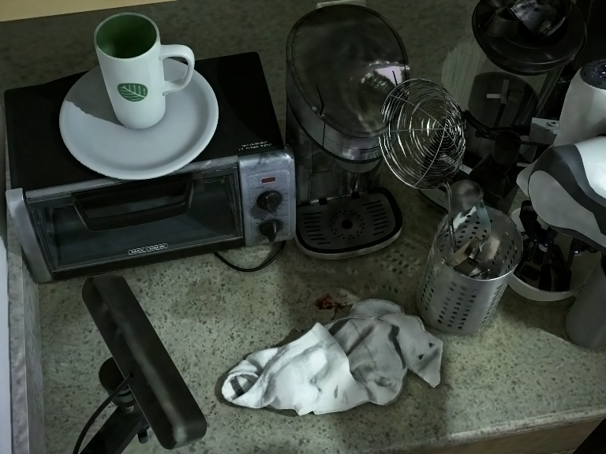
Estimate the distance that separates the spot at <550, 320> and the silver round strainer at pixel <464, 123>. Use m.
Answer: About 0.36 m.
Estimate the distance that separates the silver utensil holder at pixel <443, 320> and the spot at <379, 176>. Use m.
Answer: About 0.26 m.
Estimate the distance that separates the coffee maker drip plate at pixel <324, 221> and the spot at <562, 447>. Use m.
Answer: About 0.58 m.
Estimate the distance that separates the white plate at pixel <90, 126> and the white cloth at pixel <338, 373>. Use m.
Answer: About 0.49 m.
Estimate the distance that separates the spot at <552, 355> and the tall white mug at pixel <134, 54>. Use m.
Answer: About 0.74 m.
Estimate the distance that separates the spot at <316, 257> and the spot at <14, 307>. Use m.
Answer: About 0.45 m.
Tell me the distance from the viewpoint to the coffee maker drip plate at pixel <324, 221>. Use m.
Answer: About 1.42 m.
depth from camera for the spot at <316, 257>
Use m.
Answer: About 1.41 m.
